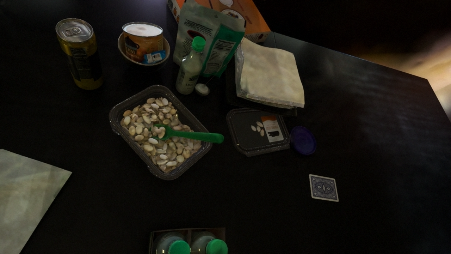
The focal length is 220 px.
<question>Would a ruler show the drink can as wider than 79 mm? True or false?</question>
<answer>False</answer>
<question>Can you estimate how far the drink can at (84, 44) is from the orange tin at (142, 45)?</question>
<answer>121 mm</answer>
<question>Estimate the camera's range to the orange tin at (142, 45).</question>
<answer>473 mm</answer>
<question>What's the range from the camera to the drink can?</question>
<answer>375 mm</answer>
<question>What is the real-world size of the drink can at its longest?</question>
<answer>143 mm</answer>
